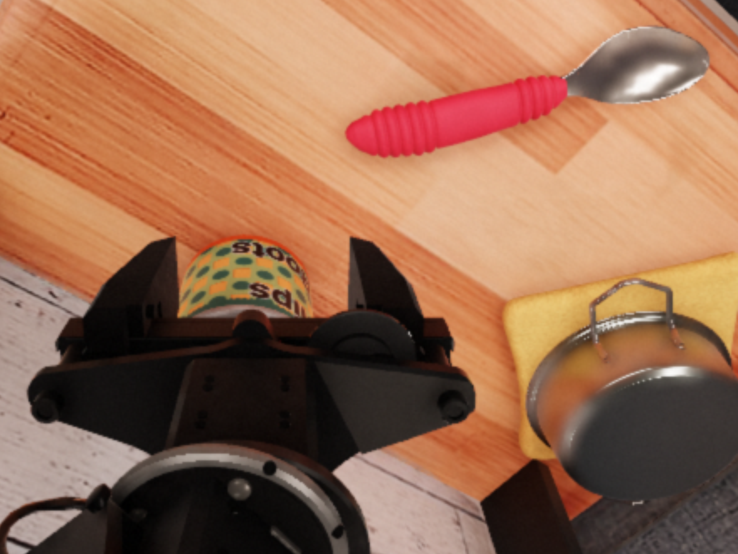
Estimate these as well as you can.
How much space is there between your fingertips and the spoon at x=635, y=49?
About 17.6 centimetres
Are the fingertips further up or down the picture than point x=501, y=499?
Up
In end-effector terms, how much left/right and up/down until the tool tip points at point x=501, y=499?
Right by 12.8 centimetres, down by 19.2 centimetres
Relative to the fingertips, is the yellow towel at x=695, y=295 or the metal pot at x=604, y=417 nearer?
The metal pot
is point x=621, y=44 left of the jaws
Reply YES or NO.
NO
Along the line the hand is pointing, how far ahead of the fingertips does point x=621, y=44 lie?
About 7.2 centimetres
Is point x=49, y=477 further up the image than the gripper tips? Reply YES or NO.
NO
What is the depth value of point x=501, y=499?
About 38.2 centimetres
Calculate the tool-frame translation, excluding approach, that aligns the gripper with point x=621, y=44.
Right by 13.9 centimetres, up by 6.5 centimetres
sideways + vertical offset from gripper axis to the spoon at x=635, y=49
Right by 14.7 centimetres, up by 6.2 centimetres
